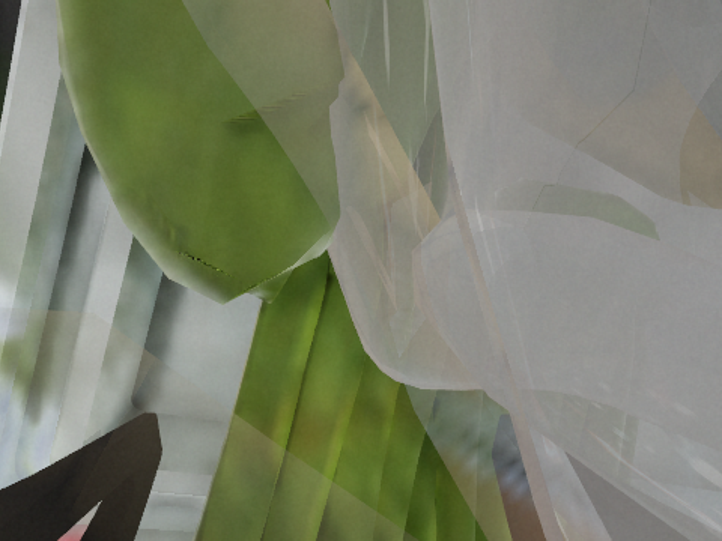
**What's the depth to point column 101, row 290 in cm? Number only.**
12.0

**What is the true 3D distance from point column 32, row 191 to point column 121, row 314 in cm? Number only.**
4.1

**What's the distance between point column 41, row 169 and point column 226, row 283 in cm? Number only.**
7.8

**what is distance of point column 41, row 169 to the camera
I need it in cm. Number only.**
10.6

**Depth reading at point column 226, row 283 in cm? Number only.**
6.8

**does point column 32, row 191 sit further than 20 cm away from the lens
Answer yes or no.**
no

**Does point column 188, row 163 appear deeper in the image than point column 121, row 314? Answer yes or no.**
no

